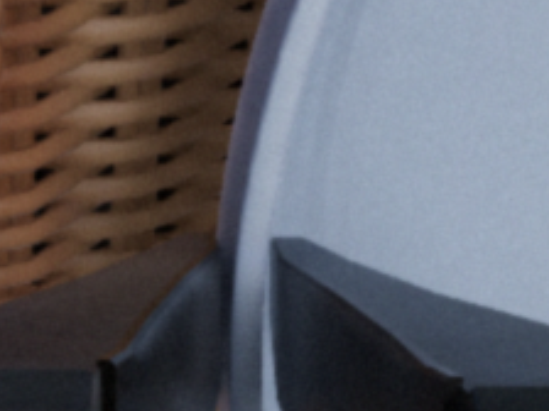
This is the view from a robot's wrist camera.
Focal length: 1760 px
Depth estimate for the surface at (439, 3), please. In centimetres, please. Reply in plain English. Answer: The surface at (439, 3) is at a depth of 21.3 centimetres.
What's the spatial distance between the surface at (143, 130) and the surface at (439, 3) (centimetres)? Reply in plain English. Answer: The straight-line distance between the surface at (143, 130) and the surface at (439, 3) is 4.8 centimetres.
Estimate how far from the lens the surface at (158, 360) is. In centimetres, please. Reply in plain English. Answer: Along the camera's viewing axis, the surface at (158, 360) is 14.3 centimetres out.
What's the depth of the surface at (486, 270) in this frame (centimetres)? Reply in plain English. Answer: Along the camera's viewing axis, the surface at (486, 270) is 23.5 centimetres out.
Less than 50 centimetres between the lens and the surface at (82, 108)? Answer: Yes
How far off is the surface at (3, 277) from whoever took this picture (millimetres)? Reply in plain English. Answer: Along the camera's viewing axis, the surface at (3, 277) is 229 millimetres out.
